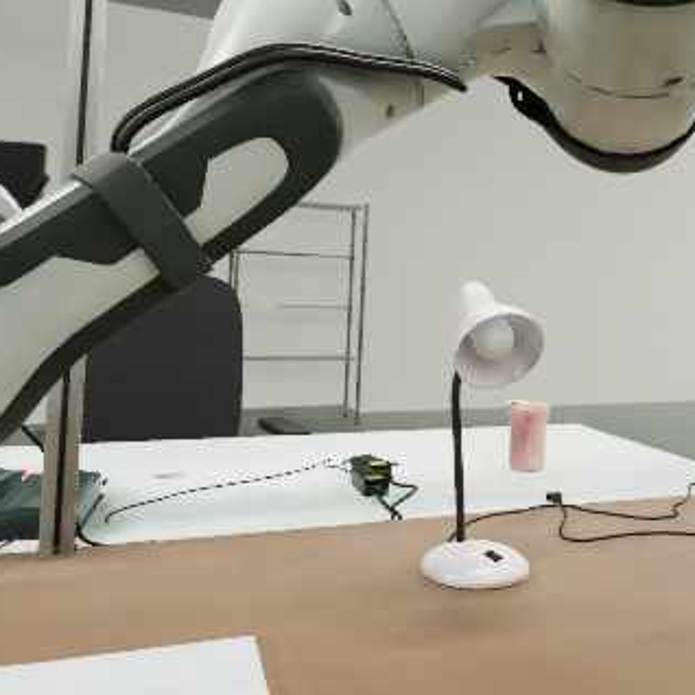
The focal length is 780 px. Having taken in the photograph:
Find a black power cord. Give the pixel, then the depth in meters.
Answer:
(554,495), 1.325 meters

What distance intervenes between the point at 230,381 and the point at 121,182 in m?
2.178

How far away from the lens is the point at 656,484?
147.8 centimetres

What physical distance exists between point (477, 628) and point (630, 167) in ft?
1.882

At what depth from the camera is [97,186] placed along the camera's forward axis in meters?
0.328

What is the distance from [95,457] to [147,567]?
710 mm

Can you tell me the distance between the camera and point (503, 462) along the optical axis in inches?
65.95

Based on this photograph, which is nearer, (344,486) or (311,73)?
(311,73)

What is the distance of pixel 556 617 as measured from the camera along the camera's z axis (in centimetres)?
87.4

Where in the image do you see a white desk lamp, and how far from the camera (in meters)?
(492, 326), 0.905 meters

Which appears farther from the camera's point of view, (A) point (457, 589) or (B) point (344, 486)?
(B) point (344, 486)

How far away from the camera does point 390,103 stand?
0.399m

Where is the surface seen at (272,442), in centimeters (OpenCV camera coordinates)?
(-16.0, 20.7, 188.8)

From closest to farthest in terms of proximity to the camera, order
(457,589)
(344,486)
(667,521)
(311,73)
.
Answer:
(311,73), (457,589), (667,521), (344,486)

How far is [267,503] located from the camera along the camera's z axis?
1365 mm

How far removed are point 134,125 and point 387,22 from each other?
5.22 inches

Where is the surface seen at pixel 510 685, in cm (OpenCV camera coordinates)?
(15.2, 30.1, 73.4)

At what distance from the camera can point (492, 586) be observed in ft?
3.132

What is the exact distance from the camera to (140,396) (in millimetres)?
2391
